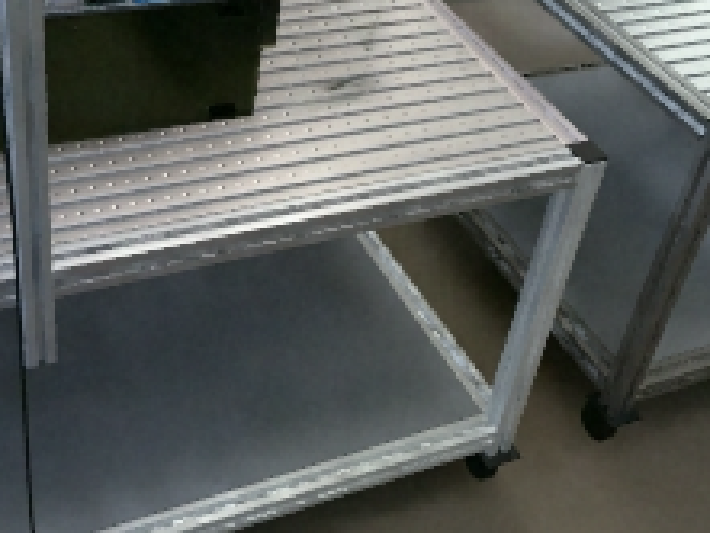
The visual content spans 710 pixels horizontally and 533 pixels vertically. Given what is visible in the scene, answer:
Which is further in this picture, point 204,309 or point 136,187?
point 204,309

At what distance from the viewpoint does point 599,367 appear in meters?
1.866

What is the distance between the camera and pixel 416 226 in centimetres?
232.7

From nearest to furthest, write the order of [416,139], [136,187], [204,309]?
[136,187], [416,139], [204,309]

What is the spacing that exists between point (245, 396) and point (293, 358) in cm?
11.5

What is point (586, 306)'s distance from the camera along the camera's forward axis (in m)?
1.976

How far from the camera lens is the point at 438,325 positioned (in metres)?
1.886

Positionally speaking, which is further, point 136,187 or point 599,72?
point 599,72

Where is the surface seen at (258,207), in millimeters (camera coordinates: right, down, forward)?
(-108, -67, 1239)

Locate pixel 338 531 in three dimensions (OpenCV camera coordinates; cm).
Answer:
(-2.5, 40.4, 173.0)

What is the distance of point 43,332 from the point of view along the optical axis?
1.135m

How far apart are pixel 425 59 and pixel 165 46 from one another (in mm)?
428

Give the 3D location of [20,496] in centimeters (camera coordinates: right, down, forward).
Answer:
(-45.2, 30.9, 151.9)

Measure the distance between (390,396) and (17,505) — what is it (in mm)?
574

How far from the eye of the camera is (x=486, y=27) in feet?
9.978

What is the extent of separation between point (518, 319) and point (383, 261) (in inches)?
17.85

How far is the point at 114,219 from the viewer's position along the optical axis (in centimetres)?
119.5

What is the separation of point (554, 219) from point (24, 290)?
2.372 ft

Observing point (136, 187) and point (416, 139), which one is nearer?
point (136, 187)

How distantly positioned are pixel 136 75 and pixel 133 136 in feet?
0.268

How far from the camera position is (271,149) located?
4.353 feet

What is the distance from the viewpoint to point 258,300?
1.873m

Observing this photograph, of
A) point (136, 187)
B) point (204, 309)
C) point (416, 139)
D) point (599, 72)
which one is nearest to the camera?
point (136, 187)
